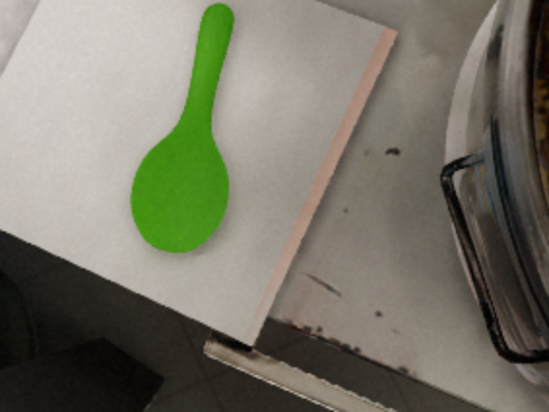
whats closer to the camera the white square slab @ (127, 16) or the spot at (522, 313)
A. the spot at (522, 313)
B. the white square slab @ (127, 16)
Answer: A
How far into the scene is the green spatula @ (175, 201), counting from the camera?
A. 1.17 meters
B. 2.32 meters
C. 0.59 meters
D. 4.62 meters
Answer: C
Compare the spot at (284, 22) with the spot at (534, 249): which one is closer to the camera?
A. the spot at (534, 249)
B. the spot at (284, 22)
Answer: A
distance camera the spot at (286, 208)
A. 0.88 meters
B. 0.60 meters
C. 1.31 meters
Answer: B
dist the spot at (534, 249) to the green spatula @ (175, 201)?
A. 0.28 meters
B. 0.48 meters
Answer: A
How far is the spot at (284, 22) to the white square slab @ (127, 16)?
A. 0.08 meters
B. 0.13 meters
Answer: B
Straight-line distance, the spot at (152, 226) to the spot at (522, 313)?
A. 0.10 meters
B. 0.06 meters
C. 0.26 meters
D. 0.16 meters
Answer: C
